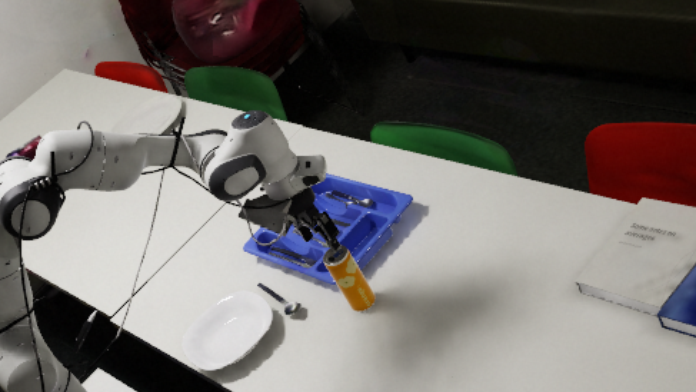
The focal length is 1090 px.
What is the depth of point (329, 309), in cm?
236.1
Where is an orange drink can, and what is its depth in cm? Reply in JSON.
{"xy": [336, 265], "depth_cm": 223.2}
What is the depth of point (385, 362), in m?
2.163
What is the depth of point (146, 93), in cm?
360.5
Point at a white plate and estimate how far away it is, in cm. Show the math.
Position in the image: (245, 314)
Edges: (193, 364), (261, 296)
Size in the image = sqrt((261 - 193)^2 + (364 - 296)^2) = 96 px
Physical size: about 21.3 cm
Depth = focal length * physical size / size in the image = 1090 * 21.3 / 96 = 241.8 cm
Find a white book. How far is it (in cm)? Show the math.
Position in the image: (666, 243)
Edges: (611, 303), (691, 206)
Size in the image = sqrt((691 - 611)^2 + (303 - 206)^2) = 126 px
Physical size: about 24.4 cm
Depth = focal length * physical size / size in the image = 1090 * 24.4 / 126 = 211.1 cm
